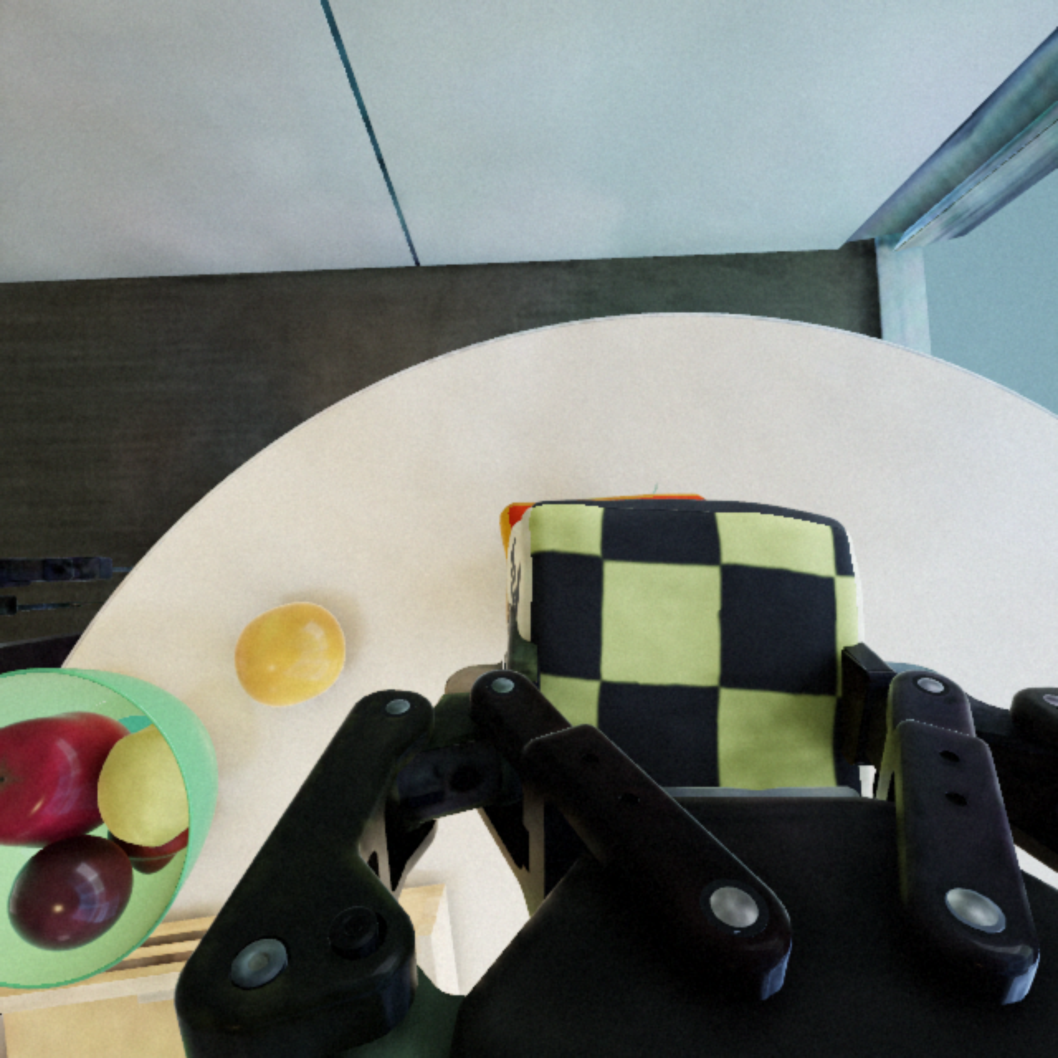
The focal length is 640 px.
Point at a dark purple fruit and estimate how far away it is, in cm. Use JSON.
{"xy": [86, 888], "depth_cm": 31.3}
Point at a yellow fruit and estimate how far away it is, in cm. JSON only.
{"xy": [283, 645], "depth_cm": 34.3}
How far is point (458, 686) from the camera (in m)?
0.127
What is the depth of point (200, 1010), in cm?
6.2
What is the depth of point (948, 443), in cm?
40.7
